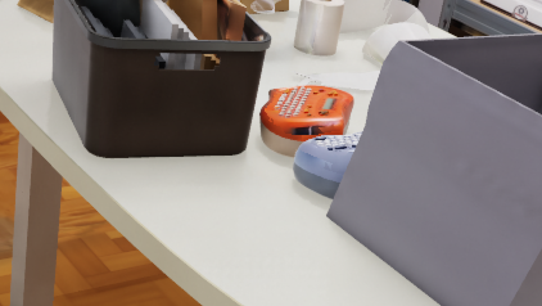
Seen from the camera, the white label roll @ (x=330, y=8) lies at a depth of 171 cm.
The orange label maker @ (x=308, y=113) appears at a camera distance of 136 cm.
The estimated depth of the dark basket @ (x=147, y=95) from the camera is 125 cm.
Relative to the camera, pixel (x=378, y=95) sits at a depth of 114 cm.
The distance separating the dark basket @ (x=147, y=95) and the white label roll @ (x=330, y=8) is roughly 55 cm.
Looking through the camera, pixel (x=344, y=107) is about 139 cm away.
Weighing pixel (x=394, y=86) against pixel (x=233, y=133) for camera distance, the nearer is pixel (x=394, y=86).
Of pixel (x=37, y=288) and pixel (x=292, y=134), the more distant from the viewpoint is pixel (x=37, y=288).
